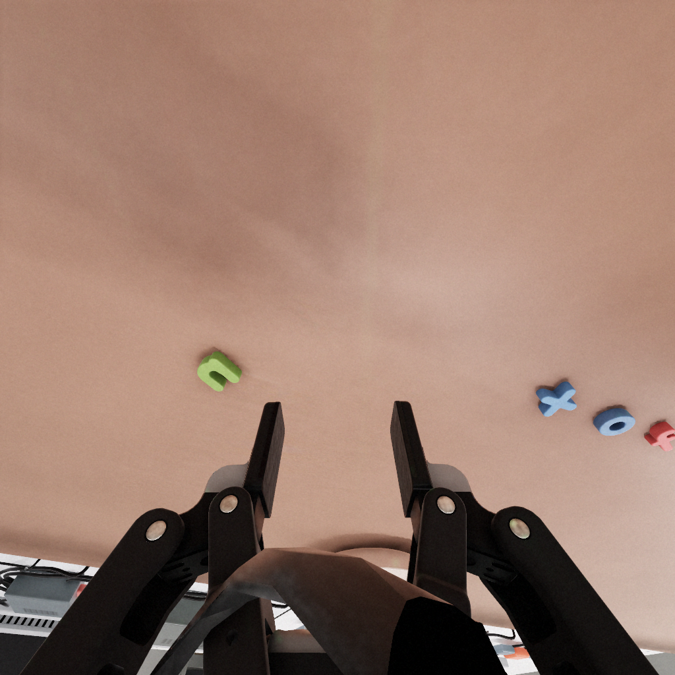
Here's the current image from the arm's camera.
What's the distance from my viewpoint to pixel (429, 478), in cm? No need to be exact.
approx. 10 centimetres
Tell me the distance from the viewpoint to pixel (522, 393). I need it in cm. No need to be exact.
approx. 23 centimetres
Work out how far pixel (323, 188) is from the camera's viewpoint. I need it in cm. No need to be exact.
approx. 15 centimetres
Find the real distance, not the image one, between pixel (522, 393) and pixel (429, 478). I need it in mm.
approx. 177 millimetres
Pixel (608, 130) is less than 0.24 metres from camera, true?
yes
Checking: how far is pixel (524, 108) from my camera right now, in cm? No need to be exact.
approx. 13 centimetres
